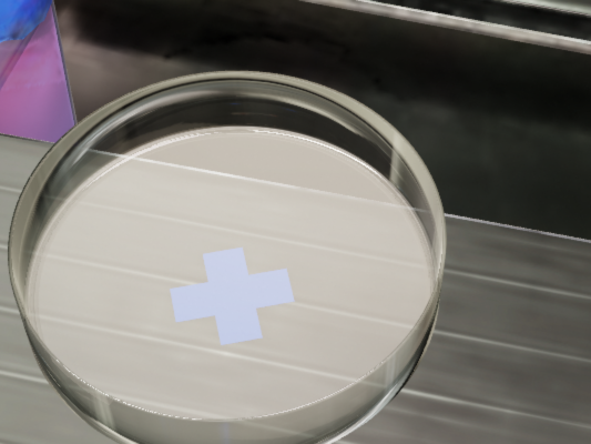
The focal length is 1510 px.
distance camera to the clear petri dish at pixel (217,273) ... 32.6 centimeters
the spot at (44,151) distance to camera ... 35.0 centimeters
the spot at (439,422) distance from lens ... 30.5 centimeters
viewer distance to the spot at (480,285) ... 32.5 centimeters
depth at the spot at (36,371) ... 31.4 centimeters
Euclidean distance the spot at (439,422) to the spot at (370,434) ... 1.4 centimeters
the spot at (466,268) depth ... 32.8 centimeters
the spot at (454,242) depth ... 33.2 centimeters
